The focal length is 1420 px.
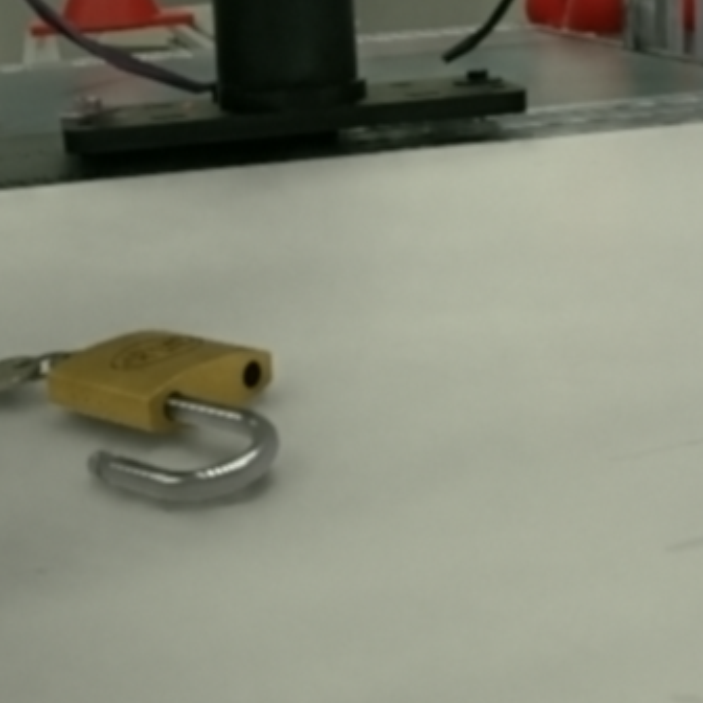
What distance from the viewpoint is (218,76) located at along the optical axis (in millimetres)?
608

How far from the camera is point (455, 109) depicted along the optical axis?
0.60m

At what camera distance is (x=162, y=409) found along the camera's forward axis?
11.08 inches

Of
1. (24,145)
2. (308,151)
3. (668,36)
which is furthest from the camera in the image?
(668,36)

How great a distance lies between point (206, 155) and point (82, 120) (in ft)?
0.18

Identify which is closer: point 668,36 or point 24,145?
point 24,145

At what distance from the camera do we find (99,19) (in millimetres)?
1343

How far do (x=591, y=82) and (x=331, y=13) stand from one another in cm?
22.9

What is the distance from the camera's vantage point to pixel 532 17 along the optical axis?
3.699ft

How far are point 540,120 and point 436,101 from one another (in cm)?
8.1

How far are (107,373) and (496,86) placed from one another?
1.237ft

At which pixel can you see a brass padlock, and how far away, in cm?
(189, 379), 28.6 cm

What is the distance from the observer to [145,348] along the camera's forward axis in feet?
0.99

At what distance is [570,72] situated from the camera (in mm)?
821

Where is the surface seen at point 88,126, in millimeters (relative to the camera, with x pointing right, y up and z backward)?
(-109, 93, -580)

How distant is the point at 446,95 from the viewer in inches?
23.90

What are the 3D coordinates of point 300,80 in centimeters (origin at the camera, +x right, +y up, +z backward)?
(-2.1, 11.4, -58.9)
